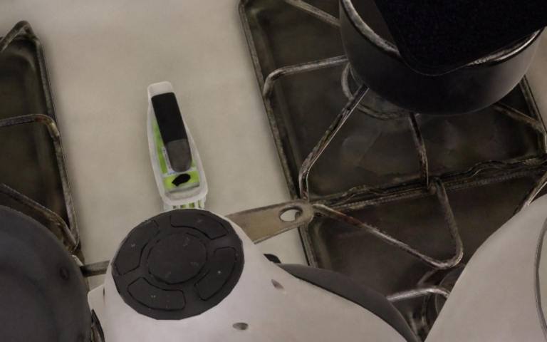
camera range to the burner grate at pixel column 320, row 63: 133cm.
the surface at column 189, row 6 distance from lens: 141cm.
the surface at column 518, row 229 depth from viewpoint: 67cm.
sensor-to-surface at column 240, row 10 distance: 139cm.
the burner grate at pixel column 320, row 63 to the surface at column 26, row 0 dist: 27cm.
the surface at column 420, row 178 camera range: 130cm.
